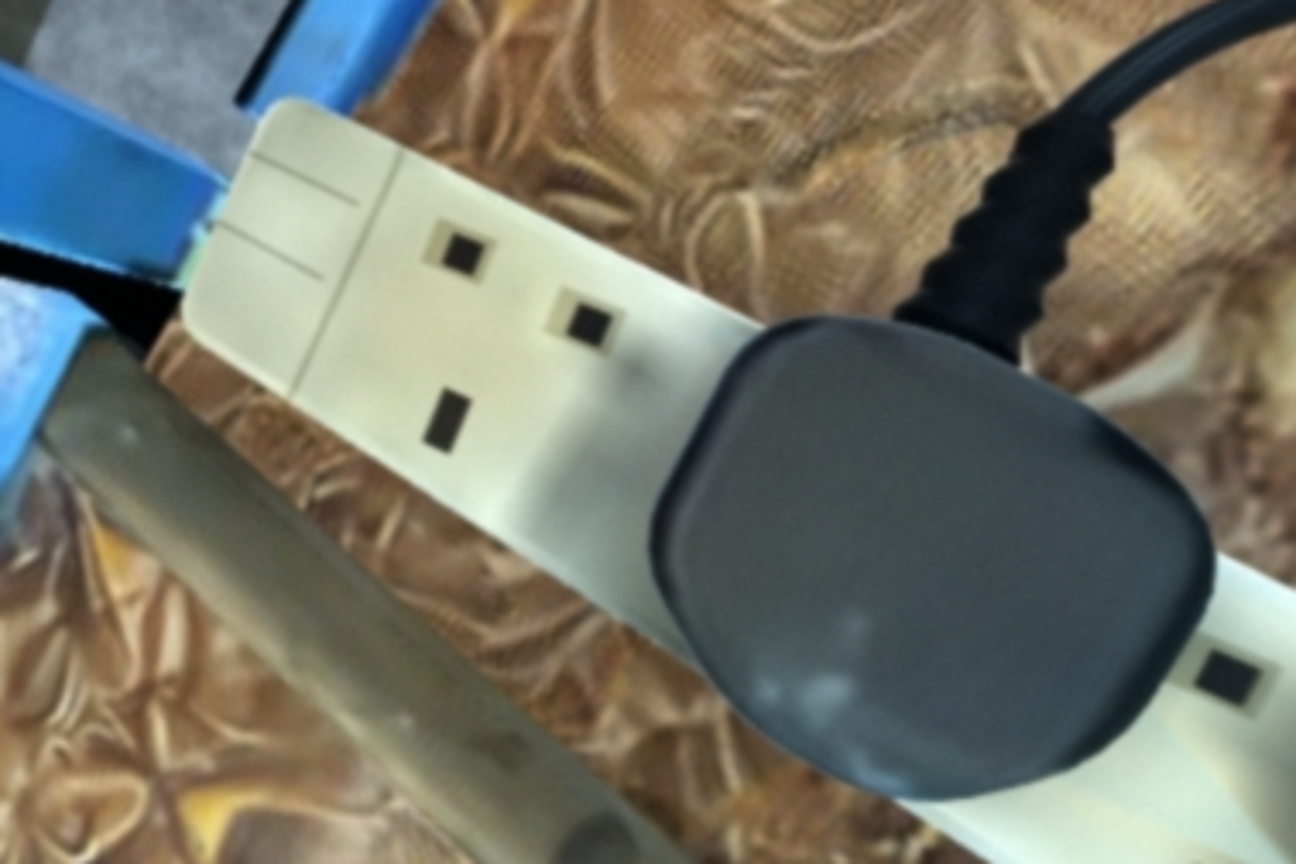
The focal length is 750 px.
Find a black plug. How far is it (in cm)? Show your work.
Location: (1023, 601)
Opposite edges: (840, 316), (1144, 709)
Apparent span = sqrt((1144 - 840)^2 + (709 - 316)^2) = 497 px
Real span: about 4.6 cm
Depth = focal length * real span / apparent span = 750 * 4.6 / 497 = 6.9 cm
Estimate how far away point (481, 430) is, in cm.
11.2
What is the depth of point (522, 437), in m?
0.110
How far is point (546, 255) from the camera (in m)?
0.110
